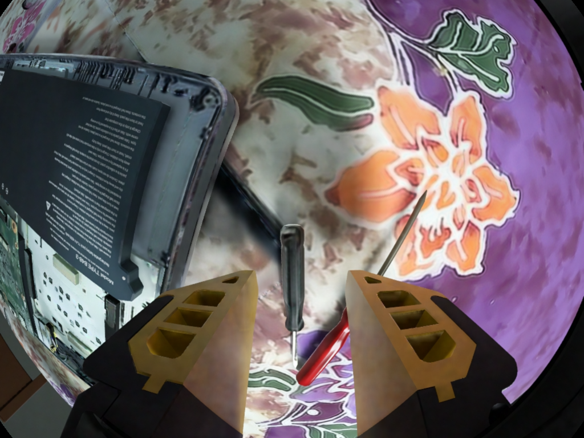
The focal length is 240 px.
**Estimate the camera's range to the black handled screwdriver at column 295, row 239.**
about 9.7 centimetres

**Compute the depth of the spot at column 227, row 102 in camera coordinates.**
about 7.8 centimetres

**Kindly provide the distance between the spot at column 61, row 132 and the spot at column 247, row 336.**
about 12.4 centimetres

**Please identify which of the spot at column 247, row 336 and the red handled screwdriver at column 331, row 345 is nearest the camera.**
the spot at column 247, row 336

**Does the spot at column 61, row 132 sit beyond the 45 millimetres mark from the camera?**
yes

